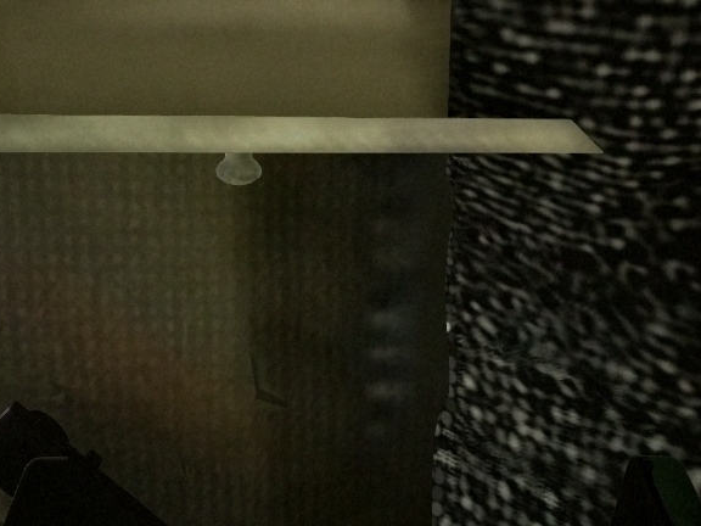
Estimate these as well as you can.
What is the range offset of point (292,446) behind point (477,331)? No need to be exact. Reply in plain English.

Point (292,446) is more remote from the camera than point (477,331) by 0.58 m.

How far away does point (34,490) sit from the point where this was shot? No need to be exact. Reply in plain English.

The camera is separated from point (34,490) by 0.11 m.

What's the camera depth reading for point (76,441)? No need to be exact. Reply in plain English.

Point (76,441) is at a depth of 0.92 m.

